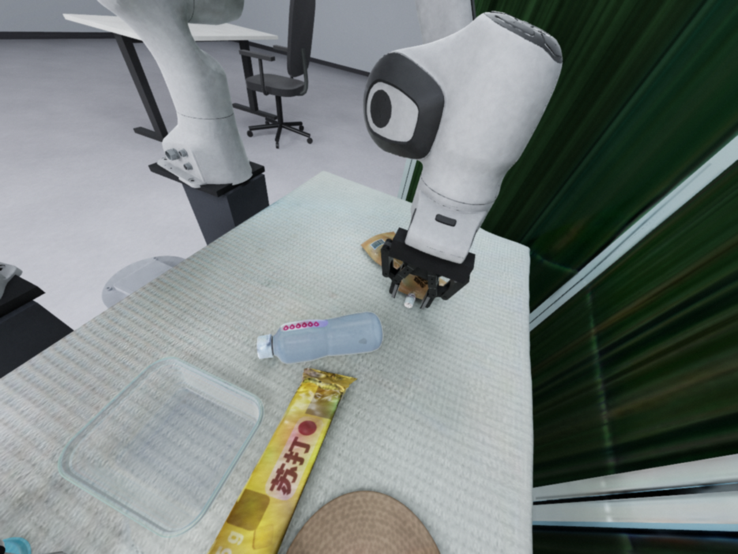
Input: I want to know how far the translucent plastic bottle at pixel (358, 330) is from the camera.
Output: The camera is 34.4 cm from the translucent plastic bottle at pixel (358, 330).
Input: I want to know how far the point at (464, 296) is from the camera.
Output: The camera is 49.2 cm from the point at (464, 296).
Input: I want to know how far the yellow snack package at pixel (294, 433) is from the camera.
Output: The camera is 26.3 cm from the yellow snack package at pixel (294, 433).
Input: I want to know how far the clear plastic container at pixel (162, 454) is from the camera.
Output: The camera is 26.9 cm from the clear plastic container at pixel (162, 454).
